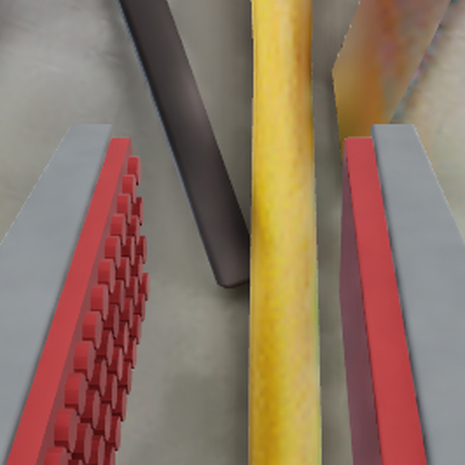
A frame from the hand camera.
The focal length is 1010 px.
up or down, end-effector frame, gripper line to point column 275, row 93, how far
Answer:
up by 4 mm
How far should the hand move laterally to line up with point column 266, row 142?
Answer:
right by 2 mm
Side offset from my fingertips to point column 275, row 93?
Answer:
right by 3 mm
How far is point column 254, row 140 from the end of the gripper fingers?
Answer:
25 mm
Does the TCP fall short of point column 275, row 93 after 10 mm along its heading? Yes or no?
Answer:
yes
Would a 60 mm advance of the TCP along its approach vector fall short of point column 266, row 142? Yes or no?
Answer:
no
